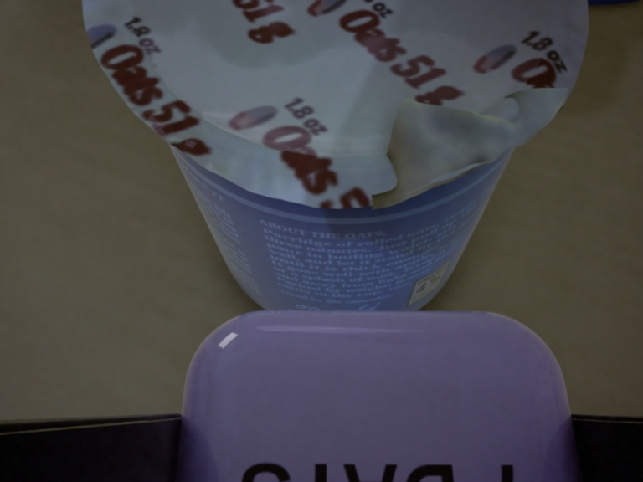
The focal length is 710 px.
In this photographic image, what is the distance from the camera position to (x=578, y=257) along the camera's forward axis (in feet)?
0.67

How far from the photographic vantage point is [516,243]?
0.21 metres

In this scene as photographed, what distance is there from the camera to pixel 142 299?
0.653ft

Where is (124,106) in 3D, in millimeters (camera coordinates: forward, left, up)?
(235, 65, 44)

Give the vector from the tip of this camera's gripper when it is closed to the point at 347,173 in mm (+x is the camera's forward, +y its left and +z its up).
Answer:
(30, 1, 37)

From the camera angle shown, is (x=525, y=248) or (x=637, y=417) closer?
(x=637, y=417)

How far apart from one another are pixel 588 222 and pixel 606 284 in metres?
0.02

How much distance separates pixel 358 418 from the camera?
2.91 inches

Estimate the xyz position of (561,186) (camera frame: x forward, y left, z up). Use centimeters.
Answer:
(21.7, -7.3, 1.7)

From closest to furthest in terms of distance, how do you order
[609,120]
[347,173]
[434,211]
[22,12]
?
1. [347,173]
2. [434,211]
3. [609,120]
4. [22,12]

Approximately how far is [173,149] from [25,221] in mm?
91

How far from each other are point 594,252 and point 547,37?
0.09m

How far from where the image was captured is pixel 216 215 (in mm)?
155

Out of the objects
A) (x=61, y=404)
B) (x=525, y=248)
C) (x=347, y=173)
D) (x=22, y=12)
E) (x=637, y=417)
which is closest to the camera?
(x=637, y=417)

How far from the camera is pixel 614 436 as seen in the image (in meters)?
0.07

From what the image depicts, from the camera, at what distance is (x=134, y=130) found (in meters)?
0.23

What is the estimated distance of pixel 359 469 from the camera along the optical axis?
7.1 cm

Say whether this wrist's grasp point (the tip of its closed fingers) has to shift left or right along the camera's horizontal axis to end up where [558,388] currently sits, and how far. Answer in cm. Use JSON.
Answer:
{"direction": "right", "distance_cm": 2.1}

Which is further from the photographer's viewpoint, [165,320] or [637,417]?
[165,320]

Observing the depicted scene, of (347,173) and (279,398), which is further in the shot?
(347,173)

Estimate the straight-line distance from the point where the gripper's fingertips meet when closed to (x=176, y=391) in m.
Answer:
0.11

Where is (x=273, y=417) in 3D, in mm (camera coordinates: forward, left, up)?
(74, 5, -18)

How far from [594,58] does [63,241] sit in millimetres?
184

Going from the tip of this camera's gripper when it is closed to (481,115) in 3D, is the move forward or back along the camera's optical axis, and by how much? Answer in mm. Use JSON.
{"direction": "forward", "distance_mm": 36}

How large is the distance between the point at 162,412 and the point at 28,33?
15.1 cm

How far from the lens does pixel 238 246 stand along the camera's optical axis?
16.2 centimetres
